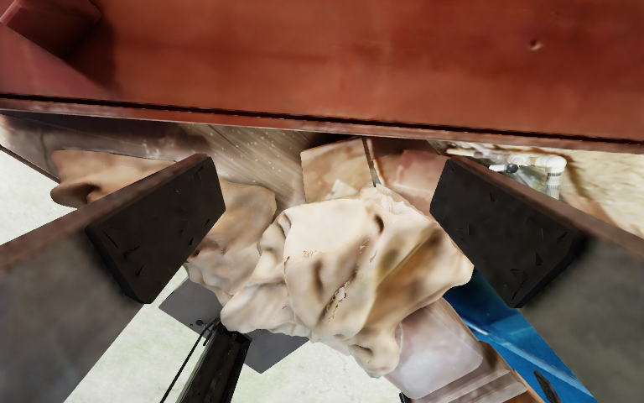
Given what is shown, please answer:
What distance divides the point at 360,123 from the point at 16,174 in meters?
1.652

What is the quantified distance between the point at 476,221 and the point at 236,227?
180 mm

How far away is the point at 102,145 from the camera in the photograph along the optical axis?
0.192 meters

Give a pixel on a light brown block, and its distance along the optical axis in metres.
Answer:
(319, 170), 0.183 metres

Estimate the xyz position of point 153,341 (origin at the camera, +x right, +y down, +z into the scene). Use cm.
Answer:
(-108.8, 89.9, 125.8)

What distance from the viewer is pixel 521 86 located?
14.7 cm

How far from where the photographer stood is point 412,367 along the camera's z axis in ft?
0.583

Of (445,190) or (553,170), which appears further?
(553,170)

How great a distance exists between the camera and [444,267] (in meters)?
0.156

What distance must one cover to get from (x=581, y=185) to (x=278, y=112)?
914 mm

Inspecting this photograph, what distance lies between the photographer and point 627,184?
467mm

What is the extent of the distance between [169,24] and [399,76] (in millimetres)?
163

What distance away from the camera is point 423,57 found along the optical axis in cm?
14.0

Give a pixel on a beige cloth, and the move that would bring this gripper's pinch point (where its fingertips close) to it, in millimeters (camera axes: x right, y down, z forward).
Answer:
(332,276), offset (4, 52, 39)

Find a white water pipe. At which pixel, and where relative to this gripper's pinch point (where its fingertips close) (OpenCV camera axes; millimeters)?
(556,168), offset (607, -80, 429)

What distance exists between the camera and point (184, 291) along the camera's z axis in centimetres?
74.7

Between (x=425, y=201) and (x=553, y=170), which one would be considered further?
(x=553, y=170)

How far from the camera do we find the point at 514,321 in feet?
2.380

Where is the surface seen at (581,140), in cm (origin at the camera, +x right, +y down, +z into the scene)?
(21.2, -5.0, 16.0)

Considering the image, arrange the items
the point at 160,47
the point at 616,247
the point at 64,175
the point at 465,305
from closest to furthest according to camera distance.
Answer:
1. the point at 616,247
2. the point at 160,47
3. the point at 64,175
4. the point at 465,305
